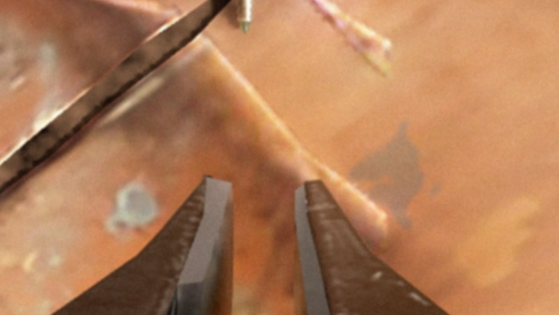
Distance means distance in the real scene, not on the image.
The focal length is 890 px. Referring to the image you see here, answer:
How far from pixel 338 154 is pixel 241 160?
2.4 cm

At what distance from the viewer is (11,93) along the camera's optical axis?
210 mm

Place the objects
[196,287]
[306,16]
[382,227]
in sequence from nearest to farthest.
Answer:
[196,287], [306,16], [382,227]

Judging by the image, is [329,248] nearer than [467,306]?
Yes

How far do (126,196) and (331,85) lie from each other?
0.190 ft

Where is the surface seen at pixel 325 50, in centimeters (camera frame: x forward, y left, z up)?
(20.9, -1.1, 2.5)

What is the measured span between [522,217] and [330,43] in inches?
2.65

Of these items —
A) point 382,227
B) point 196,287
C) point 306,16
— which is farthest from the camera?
point 382,227

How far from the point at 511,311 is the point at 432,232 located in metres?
0.033

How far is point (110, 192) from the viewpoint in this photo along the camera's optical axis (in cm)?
22.0

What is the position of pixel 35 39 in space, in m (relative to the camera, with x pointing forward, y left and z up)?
(0.206, 0.056, 0.027)

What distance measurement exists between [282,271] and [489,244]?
5.4 centimetres

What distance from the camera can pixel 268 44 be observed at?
0.682 ft

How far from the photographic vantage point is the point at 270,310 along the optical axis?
234 mm

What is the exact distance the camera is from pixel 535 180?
22.2cm

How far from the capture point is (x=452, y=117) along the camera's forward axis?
21.6cm

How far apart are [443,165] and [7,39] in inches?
4.26

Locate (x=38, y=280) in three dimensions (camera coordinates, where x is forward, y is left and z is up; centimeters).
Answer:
(22.9, 6.2, -3.2)

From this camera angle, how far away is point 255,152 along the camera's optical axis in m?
0.218

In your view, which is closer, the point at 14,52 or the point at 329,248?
the point at 329,248

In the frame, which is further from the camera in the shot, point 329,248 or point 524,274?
point 524,274

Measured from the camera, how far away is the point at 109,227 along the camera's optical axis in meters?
0.224

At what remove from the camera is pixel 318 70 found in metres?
0.211
